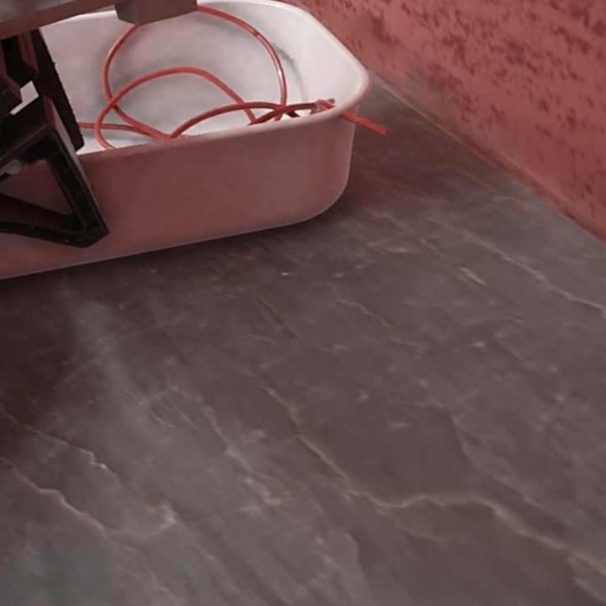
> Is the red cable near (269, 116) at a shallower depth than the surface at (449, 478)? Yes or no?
No
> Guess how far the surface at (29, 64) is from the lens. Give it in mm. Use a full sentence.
From the lens, the surface at (29, 64) is about 400 mm away.
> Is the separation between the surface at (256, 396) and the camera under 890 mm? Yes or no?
Yes
